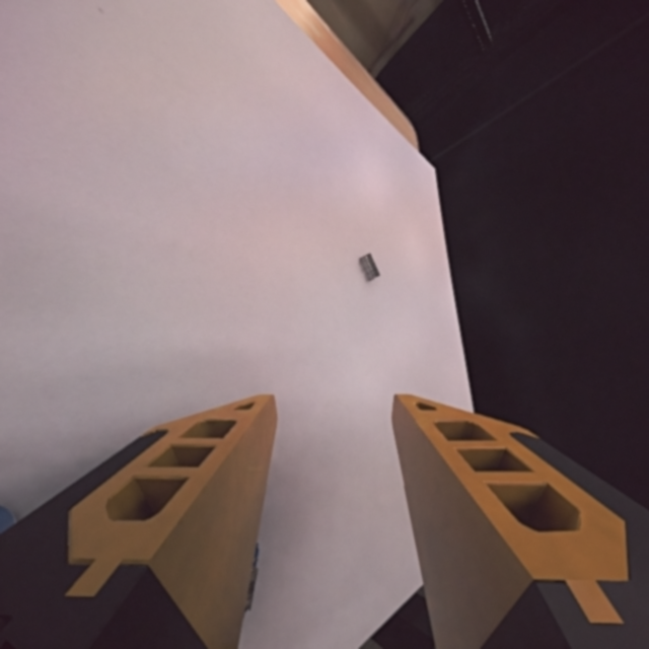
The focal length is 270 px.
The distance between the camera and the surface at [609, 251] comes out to 85 cm.
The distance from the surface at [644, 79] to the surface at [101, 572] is 146 cm.
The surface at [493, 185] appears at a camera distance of 107 cm.
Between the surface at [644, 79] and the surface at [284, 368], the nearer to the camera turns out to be the surface at [284, 368].
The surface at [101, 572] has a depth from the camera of 3 cm.
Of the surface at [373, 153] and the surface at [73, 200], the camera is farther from the surface at [373, 153].
